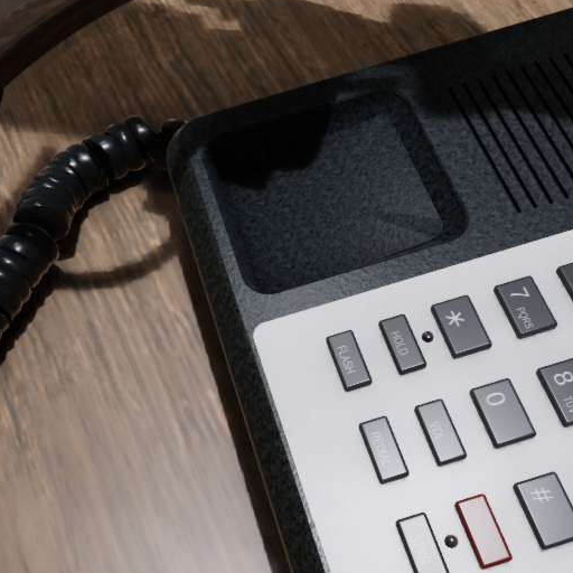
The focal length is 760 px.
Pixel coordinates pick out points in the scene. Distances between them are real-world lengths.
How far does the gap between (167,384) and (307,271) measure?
4.9 centimetres

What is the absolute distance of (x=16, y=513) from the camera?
182 millimetres

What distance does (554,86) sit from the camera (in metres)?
0.21

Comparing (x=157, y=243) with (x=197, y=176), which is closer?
(x=197, y=176)

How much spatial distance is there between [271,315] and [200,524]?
5.6 centimetres

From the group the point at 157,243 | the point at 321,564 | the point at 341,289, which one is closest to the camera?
the point at 321,564

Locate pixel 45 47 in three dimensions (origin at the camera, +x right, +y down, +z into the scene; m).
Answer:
(-0.086, -0.085, 0.268)

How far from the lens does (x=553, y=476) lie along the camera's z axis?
0.510 feet

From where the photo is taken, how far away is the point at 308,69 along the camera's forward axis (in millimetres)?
273

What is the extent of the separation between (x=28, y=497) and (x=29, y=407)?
25mm

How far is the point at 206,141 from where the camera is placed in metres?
0.21

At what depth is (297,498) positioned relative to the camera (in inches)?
6.21

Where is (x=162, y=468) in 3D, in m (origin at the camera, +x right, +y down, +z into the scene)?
(-0.032, 0.047, 0.191)

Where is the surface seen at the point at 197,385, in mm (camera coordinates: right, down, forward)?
(-24, 27, 204)

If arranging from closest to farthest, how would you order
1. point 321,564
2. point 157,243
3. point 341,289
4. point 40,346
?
point 321,564, point 341,289, point 40,346, point 157,243

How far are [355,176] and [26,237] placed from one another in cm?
9.1

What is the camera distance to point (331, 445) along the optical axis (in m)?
0.16

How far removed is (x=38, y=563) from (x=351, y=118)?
14.3cm

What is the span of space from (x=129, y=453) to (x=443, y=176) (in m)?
0.11

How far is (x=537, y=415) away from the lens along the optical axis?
16.4 centimetres

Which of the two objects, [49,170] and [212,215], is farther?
[49,170]

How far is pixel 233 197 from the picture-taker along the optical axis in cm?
21.0
